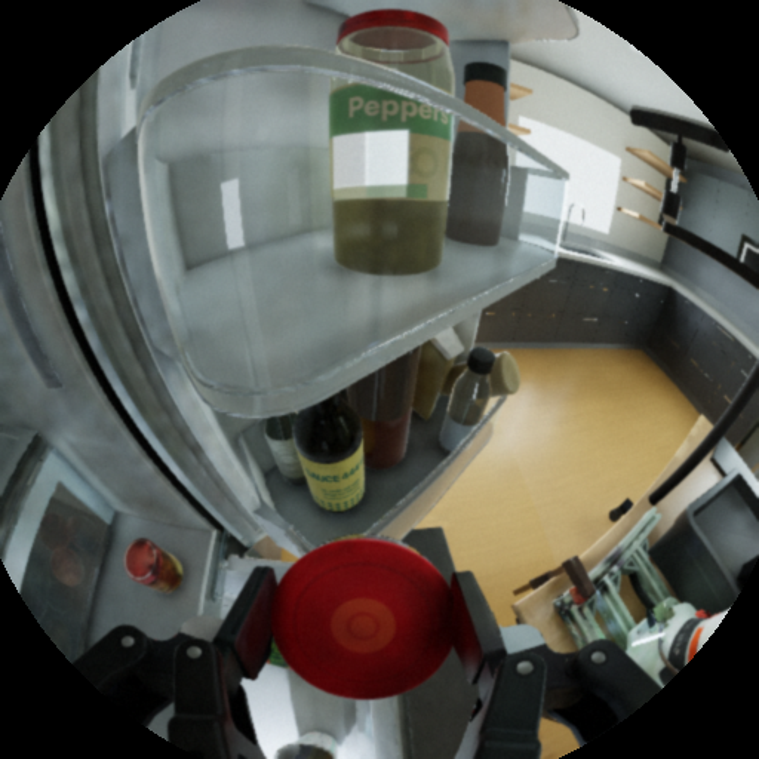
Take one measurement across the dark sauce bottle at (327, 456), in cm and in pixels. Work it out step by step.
Actual size ≈ 6.0 cm
Edge pixels: (302, 465), (363, 445)
Size in pixels = √((363 - 302)² + (465 - 445)²) = 64 px
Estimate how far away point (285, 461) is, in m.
0.30
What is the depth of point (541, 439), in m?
1.53
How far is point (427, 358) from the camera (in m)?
0.38
